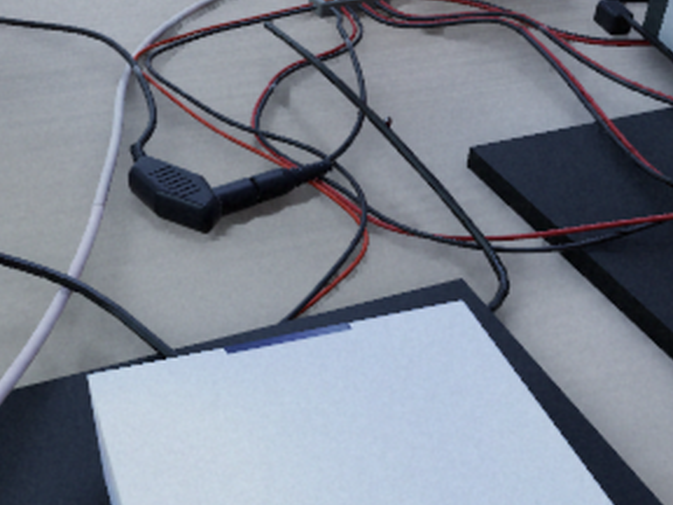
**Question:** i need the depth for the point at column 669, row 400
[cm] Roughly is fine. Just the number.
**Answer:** 27

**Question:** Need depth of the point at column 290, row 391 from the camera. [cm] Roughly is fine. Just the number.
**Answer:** 20

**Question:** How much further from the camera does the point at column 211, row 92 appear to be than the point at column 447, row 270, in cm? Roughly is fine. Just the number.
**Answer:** 9

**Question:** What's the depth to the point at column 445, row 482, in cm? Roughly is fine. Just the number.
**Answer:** 18

